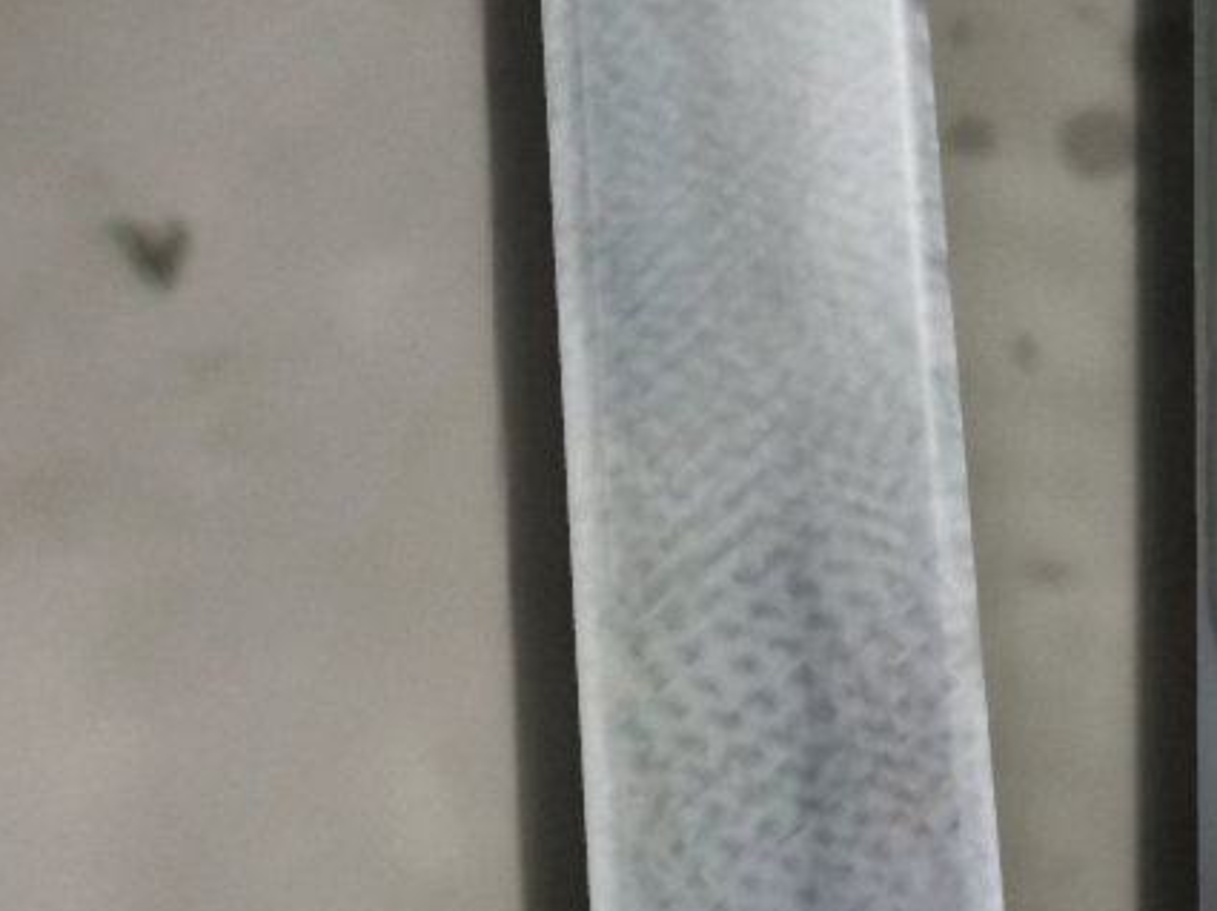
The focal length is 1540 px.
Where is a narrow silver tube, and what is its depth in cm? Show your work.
Position in the image: (820, 889)
Opposite edges: (570, 552), (973, 530)
Apparent size = √((973 - 570)² + (552 - 530)²) = 404 px
True size ≈ 2.3 cm
Depth = focal length · true size / apparent size = 1540 · 2.3 / 404 = 8.8 cm
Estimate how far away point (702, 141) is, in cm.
9.2
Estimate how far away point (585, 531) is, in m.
0.090
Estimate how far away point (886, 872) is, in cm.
8.7
